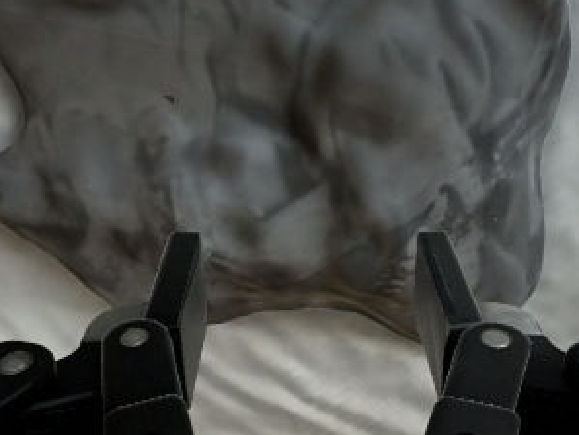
- What's the difference between how far point column 39, row 221 is and how far point column 449, row 188 is from the camera?
A. 165 mm
B. 36 mm
C. 77 mm
D. 354 mm
- C
- How far into the scene is point column 162, row 365, counting from the camera?
A. 197 mm
B. 121 mm
- B
- From this vantage point, how far off is point column 295, row 65?
A. 347 mm
B. 179 mm
- A
- Please report the distance between the lens and point column 576, row 309.
A. 119 mm
B. 227 mm
C. 436 mm
D. 62 mm
- C
